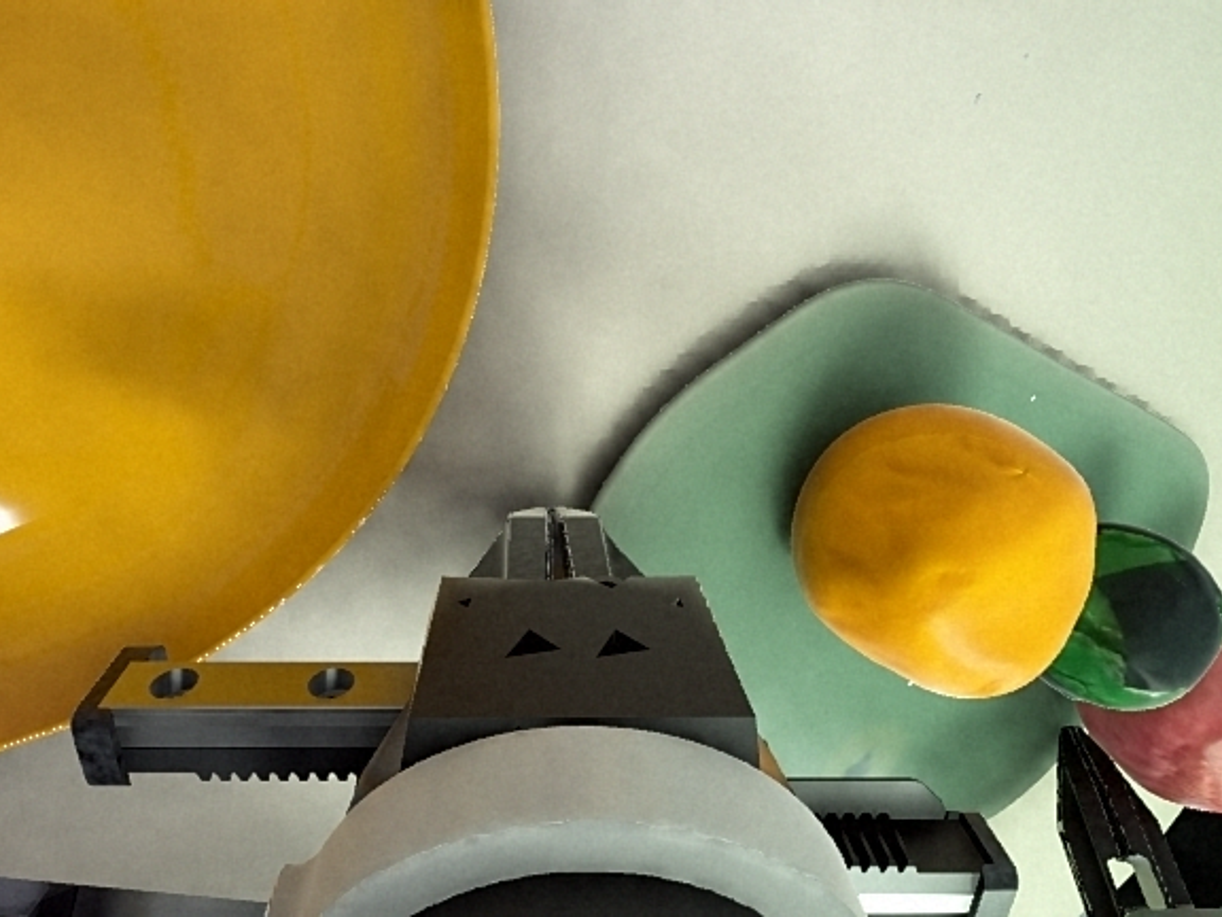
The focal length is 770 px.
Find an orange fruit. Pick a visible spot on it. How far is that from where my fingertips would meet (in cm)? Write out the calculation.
Where the fingertips would meet: at (549, 514), depth ≈ 18.3 cm
Orange fruit: at (883, 548), depth ≈ 16.6 cm
Forward = object depth − fingertip depth = 16.6 − 18.3 = -1.7 cm
Right of the fingertips ≈ 7.2 cm
Down from the fingertips ≈ 0.6 cm
Distance = √(forward² + right² + down²) = √((-1.7)² + 7.2² + 0.6²) = 7.4 cm
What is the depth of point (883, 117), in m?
0.177
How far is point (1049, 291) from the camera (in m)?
0.226
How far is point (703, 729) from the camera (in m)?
0.077
